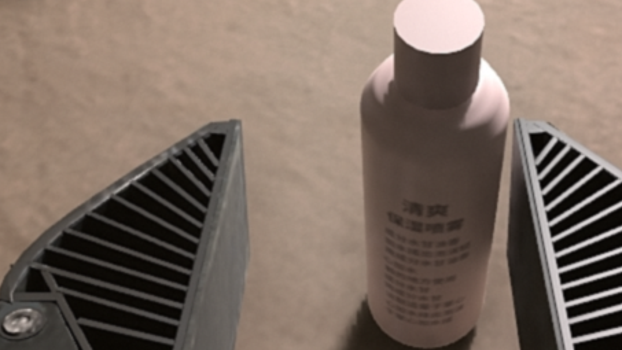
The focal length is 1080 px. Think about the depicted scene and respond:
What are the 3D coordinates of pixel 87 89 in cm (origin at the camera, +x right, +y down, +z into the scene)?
(-4.6, -1.8, 22.8)

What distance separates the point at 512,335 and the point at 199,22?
99mm

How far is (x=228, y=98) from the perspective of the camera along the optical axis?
224 mm

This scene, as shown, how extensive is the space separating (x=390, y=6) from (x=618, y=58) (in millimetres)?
51

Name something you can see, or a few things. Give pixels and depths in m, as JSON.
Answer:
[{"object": "small pink bottle", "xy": [431, 76], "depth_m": 0.135}]

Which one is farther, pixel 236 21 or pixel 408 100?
pixel 236 21

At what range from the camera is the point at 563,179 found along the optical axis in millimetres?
148

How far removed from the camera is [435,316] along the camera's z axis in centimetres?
17.7

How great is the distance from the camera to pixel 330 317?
0.193 meters

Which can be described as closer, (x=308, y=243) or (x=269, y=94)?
(x=308, y=243)

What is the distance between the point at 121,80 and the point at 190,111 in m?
0.018

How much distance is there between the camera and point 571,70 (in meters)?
0.223

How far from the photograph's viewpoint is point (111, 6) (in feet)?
0.793

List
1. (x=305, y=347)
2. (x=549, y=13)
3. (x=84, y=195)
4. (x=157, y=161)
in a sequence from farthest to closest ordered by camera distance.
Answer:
(x=549, y=13) > (x=84, y=195) > (x=305, y=347) > (x=157, y=161)

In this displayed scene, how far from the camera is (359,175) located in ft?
0.692

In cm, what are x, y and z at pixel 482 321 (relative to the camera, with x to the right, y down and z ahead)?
(3.0, 2.6, 19.1)

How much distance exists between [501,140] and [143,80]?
0.339ft

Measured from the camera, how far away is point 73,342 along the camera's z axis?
0.126m
